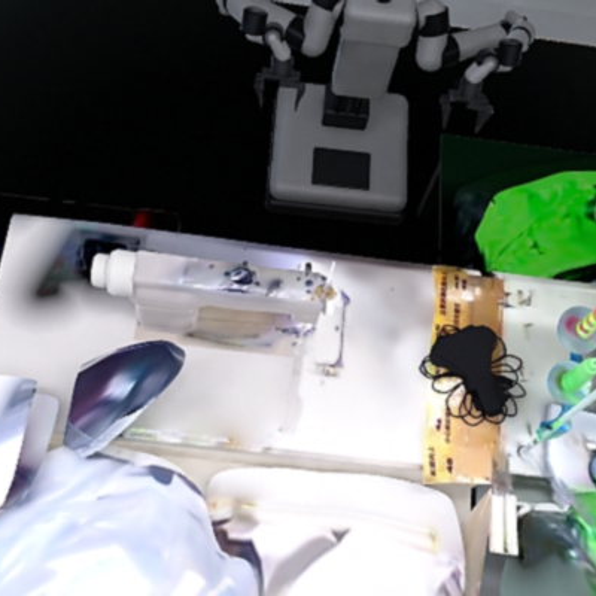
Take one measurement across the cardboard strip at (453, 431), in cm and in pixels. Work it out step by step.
Real size ≈ 18.6 cm
Endpoints: (424, 431), (500, 433)
Apparent size = sqrt((500 - 424)^2 + (433 - 431)^2) = 76 px
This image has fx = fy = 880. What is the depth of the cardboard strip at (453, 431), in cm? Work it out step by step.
Distance from the camera = focal length * real size / apparent size = 880 * 18.6 / 76 = 215.4 cm
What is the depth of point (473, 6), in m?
3.504
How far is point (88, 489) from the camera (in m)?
1.976
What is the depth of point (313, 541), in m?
2.079
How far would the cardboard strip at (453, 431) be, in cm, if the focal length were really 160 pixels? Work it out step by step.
Distance from the camera = focal length * real size / apparent size = 160 * 18.6 / 76 = 39.2 cm
